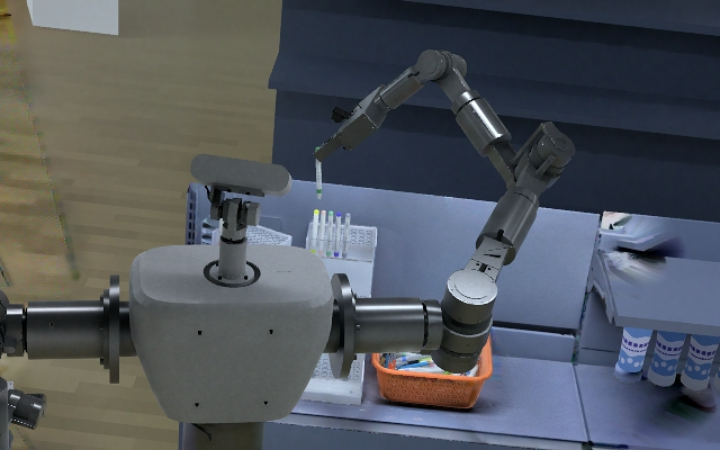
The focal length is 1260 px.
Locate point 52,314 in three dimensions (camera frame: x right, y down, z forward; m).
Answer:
(-0.483, 0.140, 1.985)

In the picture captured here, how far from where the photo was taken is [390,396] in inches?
107.39

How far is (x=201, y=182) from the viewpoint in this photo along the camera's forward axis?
1983 millimetres

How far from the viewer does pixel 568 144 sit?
2338 millimetres

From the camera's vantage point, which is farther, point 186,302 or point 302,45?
point 302,45

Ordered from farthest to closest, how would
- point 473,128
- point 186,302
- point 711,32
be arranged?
1. point 711,32
2. point 473,128
3. point 186,302

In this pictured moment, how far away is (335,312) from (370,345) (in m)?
0.081

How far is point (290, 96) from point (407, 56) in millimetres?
453

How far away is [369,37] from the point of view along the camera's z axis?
4470 millimetres

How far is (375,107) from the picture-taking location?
8.356ft

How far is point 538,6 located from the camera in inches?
161.00

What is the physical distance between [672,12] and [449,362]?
2.374 meters

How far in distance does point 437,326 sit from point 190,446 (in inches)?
18.20

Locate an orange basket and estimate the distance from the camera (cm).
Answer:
[404,385], 270.3 cm

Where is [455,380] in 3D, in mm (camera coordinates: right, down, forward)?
(202, 331, 2685)

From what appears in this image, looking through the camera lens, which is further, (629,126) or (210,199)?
(629,126)

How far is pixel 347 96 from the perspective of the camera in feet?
14.038

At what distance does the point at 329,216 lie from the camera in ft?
8.867
